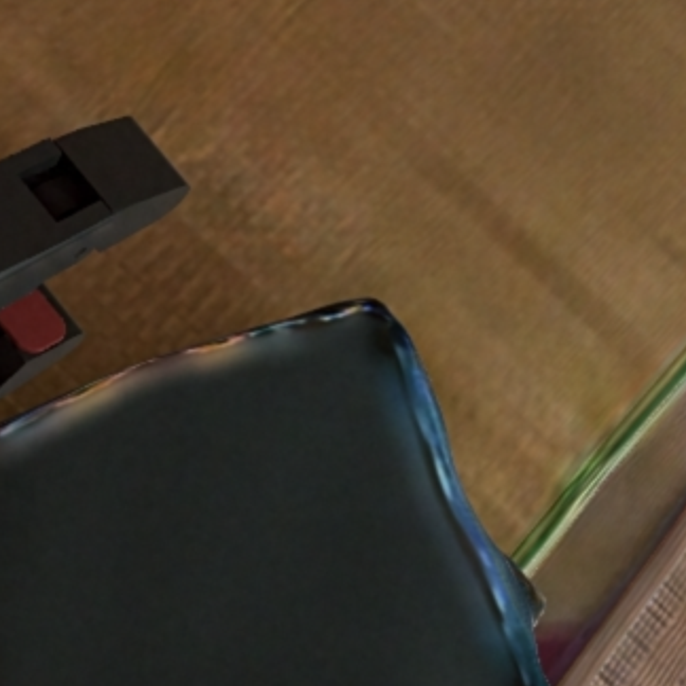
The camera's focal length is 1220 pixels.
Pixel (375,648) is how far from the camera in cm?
62.5 cm.

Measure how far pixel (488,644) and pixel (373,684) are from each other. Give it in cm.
6.6 cm.

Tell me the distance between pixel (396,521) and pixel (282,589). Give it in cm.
7.0 cm.

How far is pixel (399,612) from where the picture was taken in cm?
63.0 cm.

